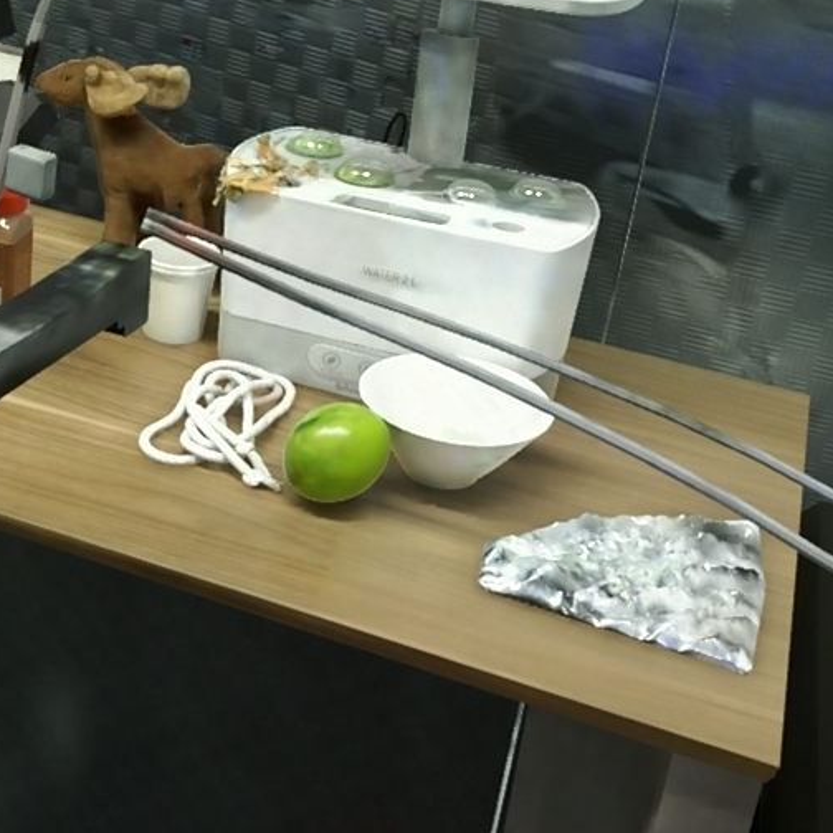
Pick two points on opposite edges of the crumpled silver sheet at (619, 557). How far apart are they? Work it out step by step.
Actual span ≈ 13.4 cm
Edges: (535, 530), (763, 603)
Span in the image = √((763 - 535)² + (603 - 530)²) = 239 px
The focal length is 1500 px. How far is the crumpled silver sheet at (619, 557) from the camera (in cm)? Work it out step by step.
Distance = focal length × actual span / span in the image = 1500 × 13.4 / 239 = 84.1 cm
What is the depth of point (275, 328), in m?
1.057
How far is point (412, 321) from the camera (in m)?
1.016
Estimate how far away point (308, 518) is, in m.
0.913
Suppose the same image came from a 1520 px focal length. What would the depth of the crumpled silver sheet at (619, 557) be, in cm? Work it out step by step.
Distance = focal length × actual span / span in the image = 1520 × 13.4 / 239 = 85.2 cm
